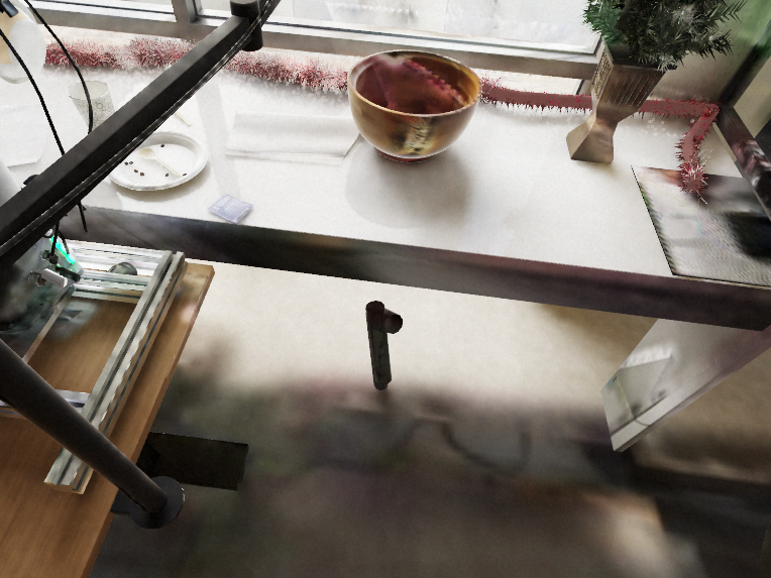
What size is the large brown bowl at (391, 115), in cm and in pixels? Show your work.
Physical size ≈ 27.3 cm
Edges: (350, 105), (477, 105)
Size in the image = 477 - 350 = 127 px
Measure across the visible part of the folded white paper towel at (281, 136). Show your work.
Physical size ≈ 31.4 cm
Edges: (229, 133), (357, 141)
Size in the image = √((357 - 229)² + (141 - 133)²) = 128 px
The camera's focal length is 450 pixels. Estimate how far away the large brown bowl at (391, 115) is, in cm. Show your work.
Depth = focal length · physical size / size in the image = 450 · 27.3 / 127 = 96.7 cm
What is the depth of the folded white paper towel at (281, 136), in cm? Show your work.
Depth = focal length · physical size / size in the image = 450 · 31.4 / 128 = 110.4 cm
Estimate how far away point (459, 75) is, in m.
1.063
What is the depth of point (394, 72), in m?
1.107
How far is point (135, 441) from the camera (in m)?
0.714
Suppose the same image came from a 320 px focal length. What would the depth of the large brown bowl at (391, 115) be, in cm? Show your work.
Depth = focal length · physical size / size in the image = 320 · 27.3 / 127 = 68.8 cm
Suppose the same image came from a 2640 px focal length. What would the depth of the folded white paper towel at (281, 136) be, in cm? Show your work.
Depth = focal length · physical size / size in the image = 2640 · 31.4 / 128 = 647.6 cm
